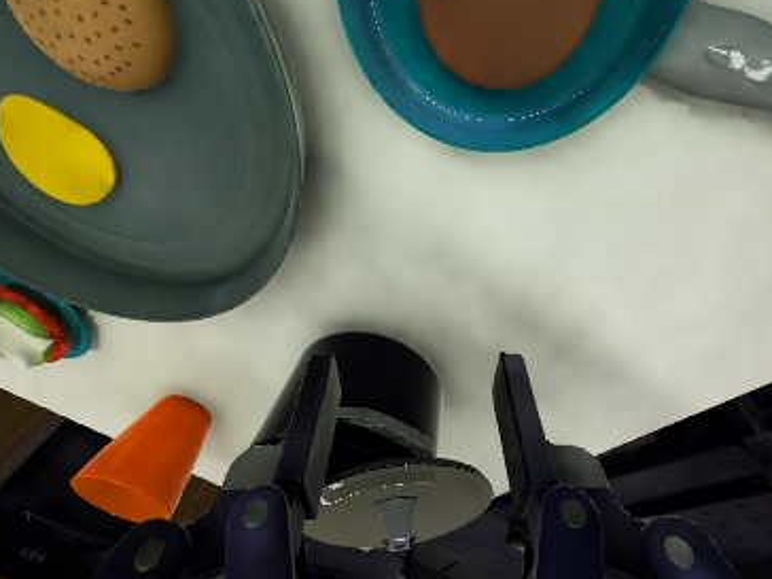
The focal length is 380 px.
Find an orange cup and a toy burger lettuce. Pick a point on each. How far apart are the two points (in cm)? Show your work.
Orange cup: at (143, 476), depth: about 28.3 cm
Toy burger lettuce: at (11, 331), depth: about 27.5 cm
Difference in the image plane: about 14.3 cm
Depth difference = 28.3 - 27.5 = 0.8 cm
Distance = sqrt(difference in the image plane^2 + depth difference^2) = sqrt(14.3^2 + 0.8^2) = 14.3 cm
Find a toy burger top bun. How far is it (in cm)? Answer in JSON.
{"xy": [124, 26], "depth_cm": 14.7}
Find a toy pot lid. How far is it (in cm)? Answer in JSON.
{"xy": [425, 512], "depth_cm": 20.6}
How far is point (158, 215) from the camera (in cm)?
22.0
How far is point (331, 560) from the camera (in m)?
1.490
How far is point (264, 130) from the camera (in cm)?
18.0
